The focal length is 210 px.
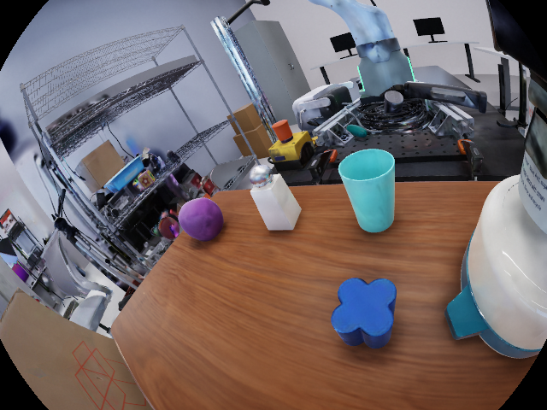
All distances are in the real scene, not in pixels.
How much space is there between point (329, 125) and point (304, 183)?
0.148 metres

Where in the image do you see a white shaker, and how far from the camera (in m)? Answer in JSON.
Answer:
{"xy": [276, 199], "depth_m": 0.218}

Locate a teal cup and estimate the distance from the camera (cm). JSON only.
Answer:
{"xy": [368, 197], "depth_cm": 15.4}

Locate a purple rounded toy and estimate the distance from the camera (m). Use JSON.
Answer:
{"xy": [206, 218], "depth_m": 0.272}

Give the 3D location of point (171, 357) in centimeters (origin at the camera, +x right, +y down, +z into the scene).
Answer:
(-10.7, 16.0, 16.1)

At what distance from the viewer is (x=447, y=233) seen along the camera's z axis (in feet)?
0.463

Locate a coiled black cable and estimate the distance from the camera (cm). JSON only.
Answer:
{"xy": [414, 118], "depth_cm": 33.0}

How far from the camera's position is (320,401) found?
0.094 meters

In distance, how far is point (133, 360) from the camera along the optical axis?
0.546ft

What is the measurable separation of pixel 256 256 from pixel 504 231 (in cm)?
22.6

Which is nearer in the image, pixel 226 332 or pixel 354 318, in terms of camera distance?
pixel 354 318

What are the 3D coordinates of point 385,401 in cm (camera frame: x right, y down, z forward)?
(6.9, 12.2, 7.5)

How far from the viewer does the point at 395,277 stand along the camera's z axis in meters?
0.142

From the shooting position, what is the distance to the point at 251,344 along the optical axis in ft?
0.490

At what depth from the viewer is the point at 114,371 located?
0.163 meters

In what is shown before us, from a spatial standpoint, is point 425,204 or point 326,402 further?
point 425,204

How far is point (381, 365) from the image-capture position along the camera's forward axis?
0.318 ft

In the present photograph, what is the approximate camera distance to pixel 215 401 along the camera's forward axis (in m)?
0.114

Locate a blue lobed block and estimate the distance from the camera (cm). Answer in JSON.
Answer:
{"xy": [376, 318], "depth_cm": 9.4}

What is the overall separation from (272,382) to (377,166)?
20.3 cm

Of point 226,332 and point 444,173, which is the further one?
point 444,173

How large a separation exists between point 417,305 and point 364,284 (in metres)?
0.055
